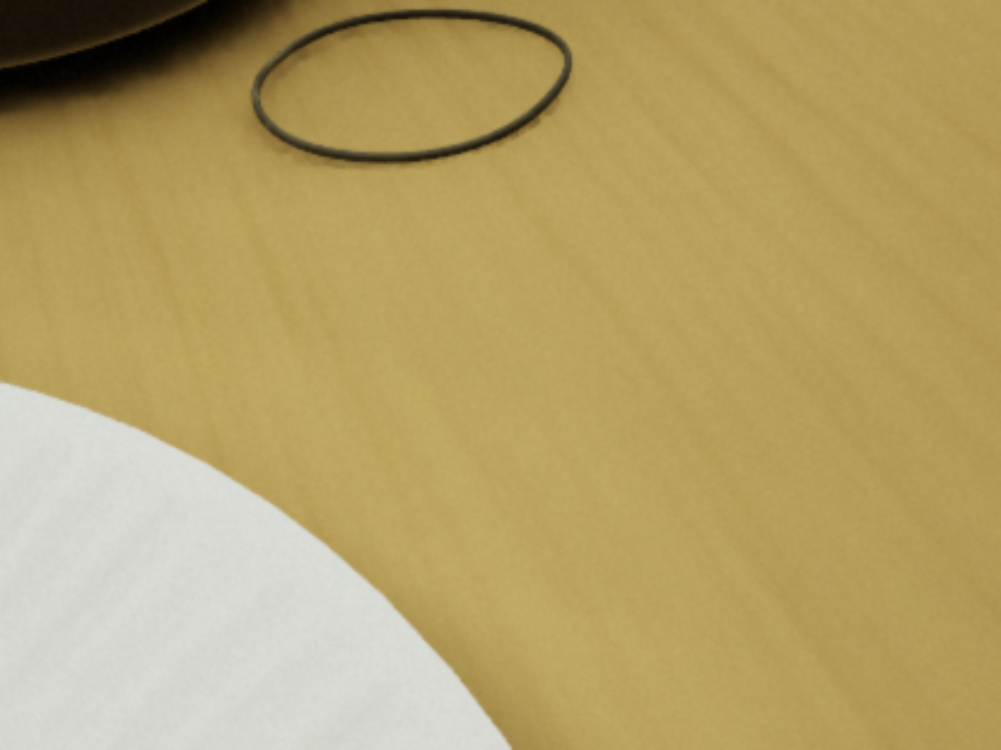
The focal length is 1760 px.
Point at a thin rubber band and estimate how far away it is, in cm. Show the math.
Pixel: (377, 155)
Opposite edges: (253, 86), (564, 86)
Size in pixels = 564 - 253 = 311 px
Physical size ≈ 4.8 cm
Depth = focal length · physical size / size in pixels = 1760 · 4.8 / 311 = 27.2 cm
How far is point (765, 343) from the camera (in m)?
0.210
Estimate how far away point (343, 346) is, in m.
0.218
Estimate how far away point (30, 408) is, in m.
0.181
